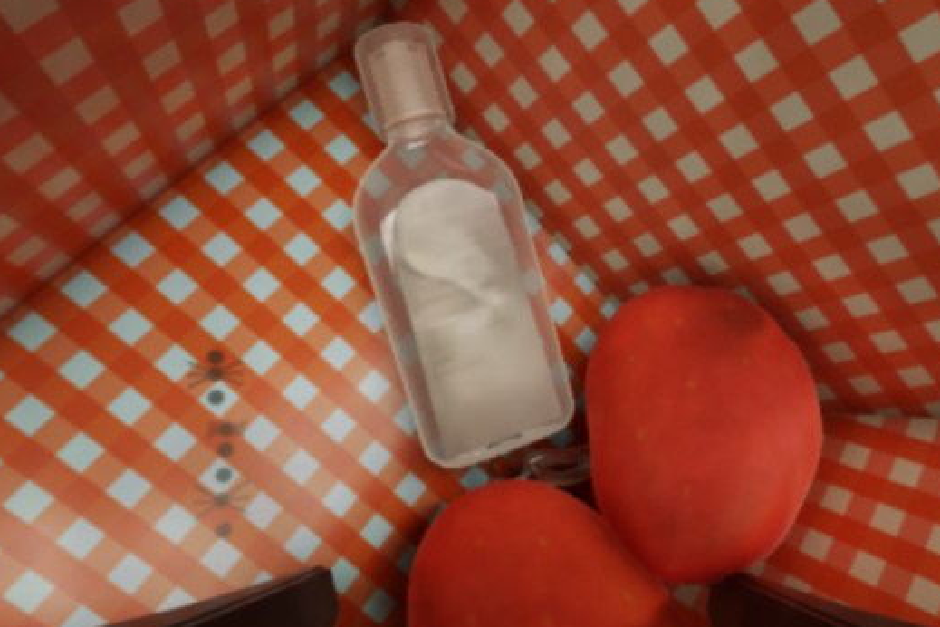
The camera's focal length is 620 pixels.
[INFO] the red plush fruit at pixel (678,386) ahead of fingertips along the gripper's axis (millimetres): 15
[INFO] the small clear bottle at pixel (451,229) distance along gripper axis (millimetres): 38
[INFO] the small clear bottle at pixel (451,229) lateral side vs the fingertips: left
